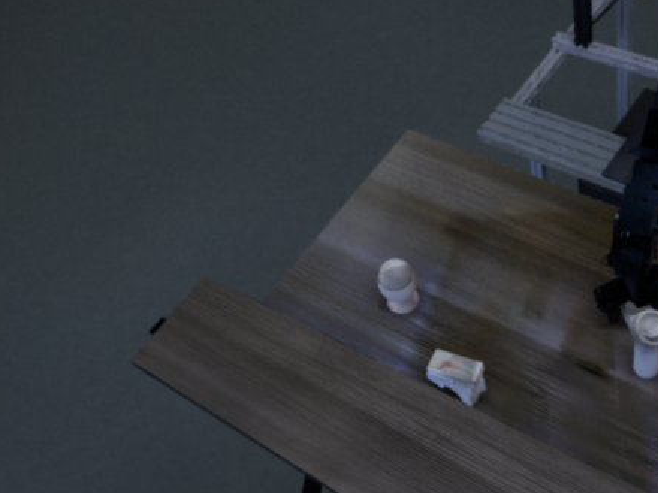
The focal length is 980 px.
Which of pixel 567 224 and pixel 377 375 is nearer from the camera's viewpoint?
pixel 377 375

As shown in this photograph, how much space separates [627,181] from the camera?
1.309 meters

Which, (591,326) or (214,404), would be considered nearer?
(214,404)

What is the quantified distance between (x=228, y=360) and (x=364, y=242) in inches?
12.32

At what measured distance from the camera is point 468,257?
51.43 inches

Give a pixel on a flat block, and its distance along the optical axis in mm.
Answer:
[464,366], 1138 mm

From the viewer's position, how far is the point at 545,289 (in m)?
1.249

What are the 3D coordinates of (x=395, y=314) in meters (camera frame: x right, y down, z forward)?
(0.087, 0.089, 1.278)

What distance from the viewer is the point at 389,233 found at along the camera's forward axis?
53.63 inches

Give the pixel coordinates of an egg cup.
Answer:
(409, 301)

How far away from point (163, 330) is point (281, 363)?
0.535ft

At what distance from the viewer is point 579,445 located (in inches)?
43.74

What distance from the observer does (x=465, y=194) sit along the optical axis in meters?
1.373

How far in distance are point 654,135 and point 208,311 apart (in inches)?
21.55

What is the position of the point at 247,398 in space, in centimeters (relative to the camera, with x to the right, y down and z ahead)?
(-9.1, 16.9, 109.8)

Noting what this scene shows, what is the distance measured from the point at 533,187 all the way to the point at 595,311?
22.1 centimetres

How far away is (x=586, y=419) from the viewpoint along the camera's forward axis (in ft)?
3.702

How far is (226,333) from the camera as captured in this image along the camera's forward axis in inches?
45.64
